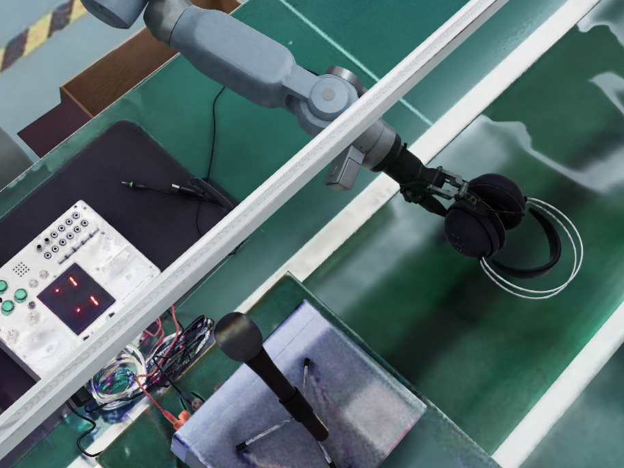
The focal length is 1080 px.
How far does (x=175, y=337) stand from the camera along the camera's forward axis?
1.608 meters

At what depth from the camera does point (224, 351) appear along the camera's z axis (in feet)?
4.389

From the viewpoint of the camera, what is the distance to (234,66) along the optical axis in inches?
60.63

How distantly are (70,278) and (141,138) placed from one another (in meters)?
0.302

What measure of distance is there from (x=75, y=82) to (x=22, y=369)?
1.876 ft

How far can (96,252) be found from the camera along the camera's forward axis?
1.610m

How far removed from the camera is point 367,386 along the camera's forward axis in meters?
1.498

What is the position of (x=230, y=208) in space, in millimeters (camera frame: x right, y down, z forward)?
(-132, -40, 1743)

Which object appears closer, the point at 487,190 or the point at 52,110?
the point at 487,190

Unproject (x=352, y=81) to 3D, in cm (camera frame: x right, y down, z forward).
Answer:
(5.9, -22.1, 156.7)

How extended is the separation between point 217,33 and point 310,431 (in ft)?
1.889

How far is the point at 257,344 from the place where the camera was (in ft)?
4.388

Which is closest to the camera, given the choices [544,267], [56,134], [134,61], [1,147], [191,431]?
[191,431]

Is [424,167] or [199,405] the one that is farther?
[424,167]

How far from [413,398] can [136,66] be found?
914 millimetres

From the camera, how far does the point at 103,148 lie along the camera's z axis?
69.33 inches

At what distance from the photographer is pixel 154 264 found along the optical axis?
1.693 metres
